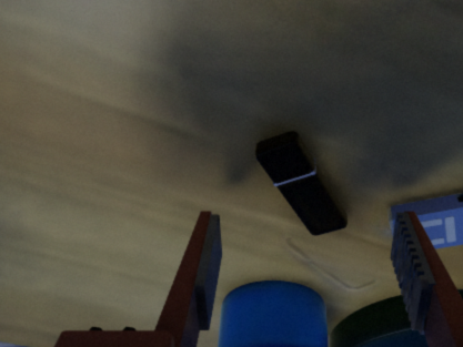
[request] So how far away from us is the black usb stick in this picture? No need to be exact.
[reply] 0.19 m
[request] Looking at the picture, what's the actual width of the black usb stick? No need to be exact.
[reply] 0.02 m
